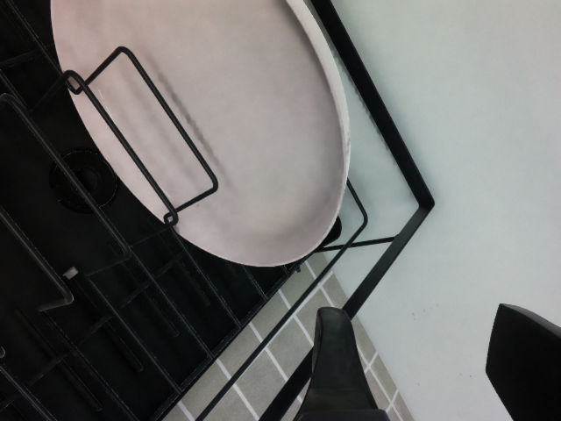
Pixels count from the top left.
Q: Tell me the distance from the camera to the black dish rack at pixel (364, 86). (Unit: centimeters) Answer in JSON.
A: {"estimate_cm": 29.5}
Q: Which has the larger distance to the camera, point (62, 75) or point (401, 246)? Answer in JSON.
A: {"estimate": "point (401, 246)"}
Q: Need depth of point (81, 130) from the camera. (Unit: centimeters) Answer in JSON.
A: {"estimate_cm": 28.4}
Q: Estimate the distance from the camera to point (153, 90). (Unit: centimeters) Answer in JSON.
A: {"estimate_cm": 21.1}
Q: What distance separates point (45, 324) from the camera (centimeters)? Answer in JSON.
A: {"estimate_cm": 25.3}
